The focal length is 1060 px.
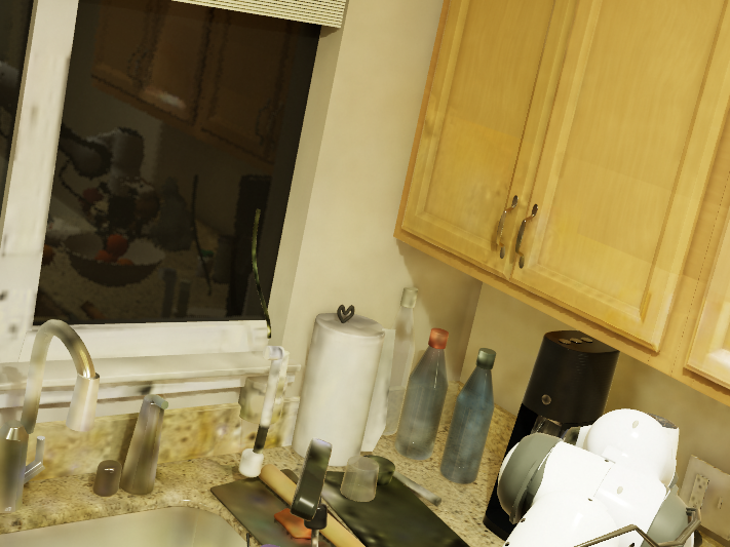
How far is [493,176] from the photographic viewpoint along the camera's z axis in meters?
2.074

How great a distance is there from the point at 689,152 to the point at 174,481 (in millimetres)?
1134

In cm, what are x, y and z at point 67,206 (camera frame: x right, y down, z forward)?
(-54.2, -12.1, 192.6)

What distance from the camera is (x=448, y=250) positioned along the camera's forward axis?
2174mm

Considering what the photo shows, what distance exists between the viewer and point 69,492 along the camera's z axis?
76.97 inches

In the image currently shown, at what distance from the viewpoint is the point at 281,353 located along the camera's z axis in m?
2.035

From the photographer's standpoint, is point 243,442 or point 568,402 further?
point 243,442

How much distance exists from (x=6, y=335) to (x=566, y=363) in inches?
40.22

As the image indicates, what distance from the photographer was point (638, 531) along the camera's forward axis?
1041 mm

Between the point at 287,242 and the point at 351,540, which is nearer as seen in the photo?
the point at 351,540

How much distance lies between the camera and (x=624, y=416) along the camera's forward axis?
1.231 metres

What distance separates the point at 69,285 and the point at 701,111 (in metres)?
1.163

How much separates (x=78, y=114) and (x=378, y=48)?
617 mm

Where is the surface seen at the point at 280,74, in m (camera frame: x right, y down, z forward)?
(-0.168, -0.397, 2.103)

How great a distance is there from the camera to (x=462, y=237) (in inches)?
83.91

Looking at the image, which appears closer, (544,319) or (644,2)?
(644,2)

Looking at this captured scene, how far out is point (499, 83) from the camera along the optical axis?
2.056m
